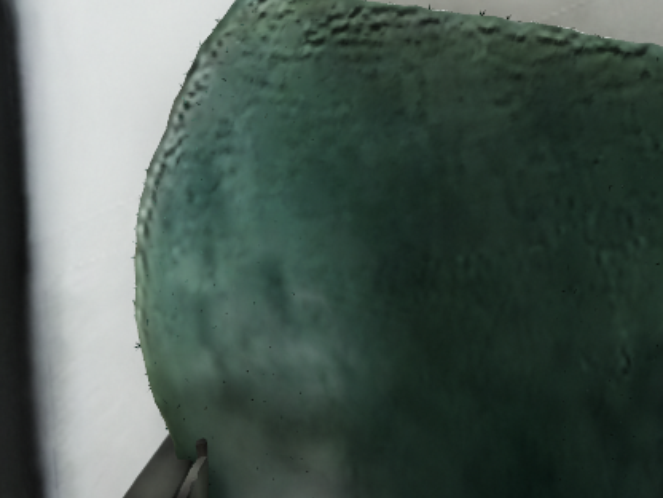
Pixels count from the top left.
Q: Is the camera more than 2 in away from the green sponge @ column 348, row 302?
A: Yes
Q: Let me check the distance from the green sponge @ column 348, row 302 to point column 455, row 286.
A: Somewhere around 0.5 in.
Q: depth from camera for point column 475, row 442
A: The camera is 3.5 in from point column 475, row 442.
